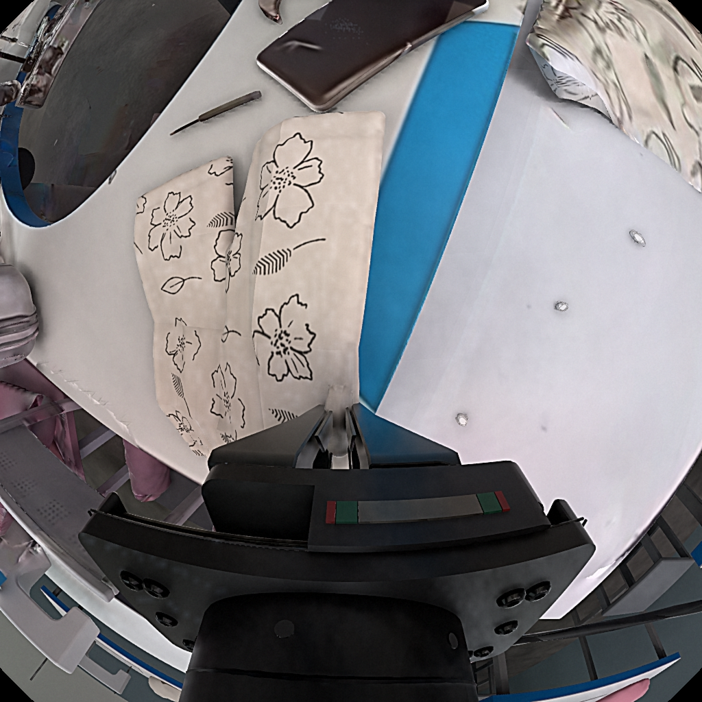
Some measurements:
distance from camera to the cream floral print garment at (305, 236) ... 13.4 centimeters
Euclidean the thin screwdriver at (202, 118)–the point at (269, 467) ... 23.9 centimeters
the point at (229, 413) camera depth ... 18.3 centimeters
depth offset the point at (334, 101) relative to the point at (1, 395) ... -23.5 centimeters
